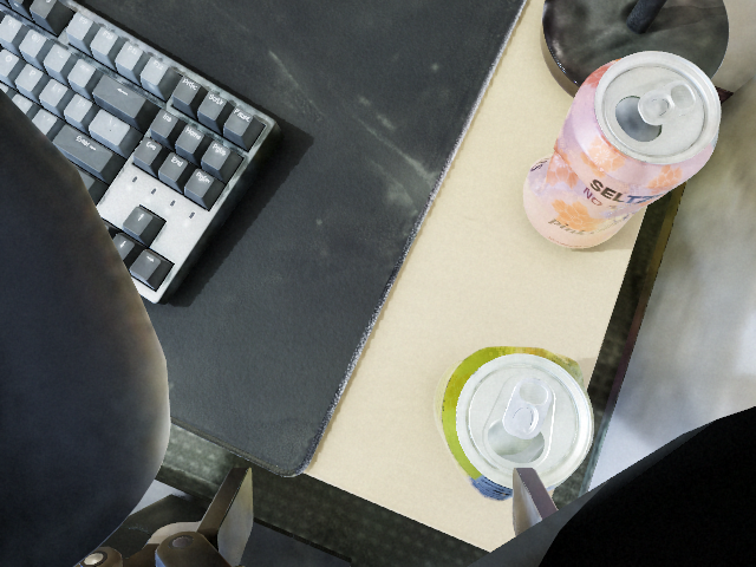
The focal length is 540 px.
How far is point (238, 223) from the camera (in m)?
0.347
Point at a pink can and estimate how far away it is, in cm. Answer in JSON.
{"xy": [632, 154], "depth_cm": 23.2}
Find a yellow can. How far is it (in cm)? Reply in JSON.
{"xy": [547, 404], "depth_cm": 21.8}
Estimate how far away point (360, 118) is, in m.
0.359
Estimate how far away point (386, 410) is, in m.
0.330
